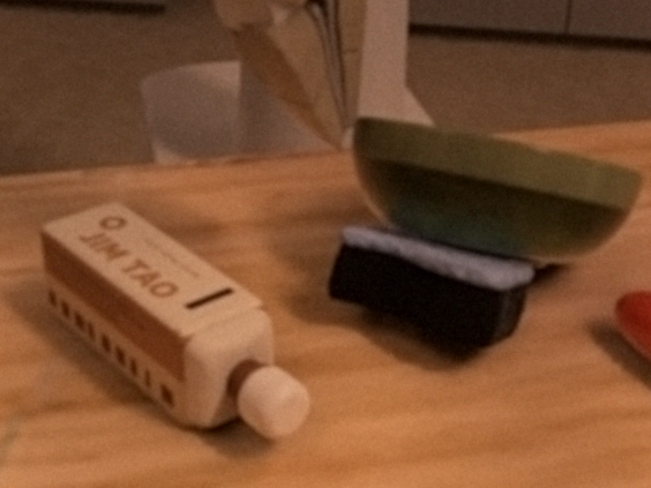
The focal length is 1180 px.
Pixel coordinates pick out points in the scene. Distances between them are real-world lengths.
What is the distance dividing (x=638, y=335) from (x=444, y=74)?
1722mm

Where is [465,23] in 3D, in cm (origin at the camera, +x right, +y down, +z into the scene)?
(29.4, -46.3, 248.0)

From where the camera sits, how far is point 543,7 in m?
2.440

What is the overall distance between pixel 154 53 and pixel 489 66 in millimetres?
688

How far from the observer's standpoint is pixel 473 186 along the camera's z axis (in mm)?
678

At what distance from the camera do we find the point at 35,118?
213.1 centimetres

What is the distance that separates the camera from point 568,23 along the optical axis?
2462 millimetres

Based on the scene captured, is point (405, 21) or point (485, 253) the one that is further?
point (405, 21)

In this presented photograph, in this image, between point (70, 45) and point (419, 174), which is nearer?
point (419, 174)

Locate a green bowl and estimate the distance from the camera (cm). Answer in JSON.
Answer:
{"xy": [516, 210], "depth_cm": 68.0}

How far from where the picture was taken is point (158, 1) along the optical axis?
256.3cm

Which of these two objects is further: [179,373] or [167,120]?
[167,120]

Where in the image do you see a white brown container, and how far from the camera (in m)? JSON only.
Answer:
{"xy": [177, 361], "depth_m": 0.615}

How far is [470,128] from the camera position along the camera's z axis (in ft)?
7.001

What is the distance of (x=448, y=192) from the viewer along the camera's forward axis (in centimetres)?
68.5

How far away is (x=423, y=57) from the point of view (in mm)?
2448

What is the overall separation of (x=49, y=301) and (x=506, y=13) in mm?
1887

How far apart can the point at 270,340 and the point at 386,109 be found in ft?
1.969

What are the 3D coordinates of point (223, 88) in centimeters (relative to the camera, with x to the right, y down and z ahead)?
(-13.1, -19.9, 151.3)
